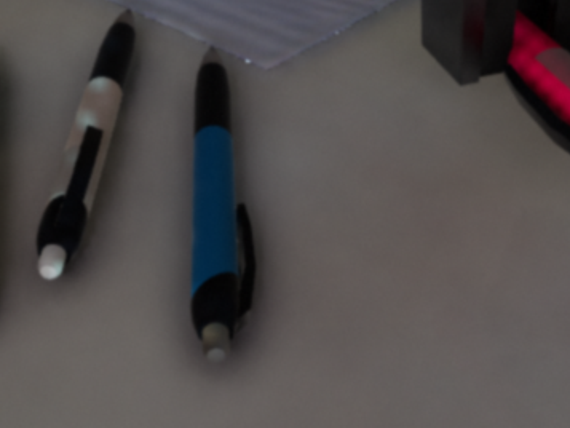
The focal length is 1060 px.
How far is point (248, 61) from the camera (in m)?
0.34
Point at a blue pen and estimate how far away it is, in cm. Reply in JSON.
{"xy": [221, 307], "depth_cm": 23.0}
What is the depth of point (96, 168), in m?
0.28
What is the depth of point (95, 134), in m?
0.28
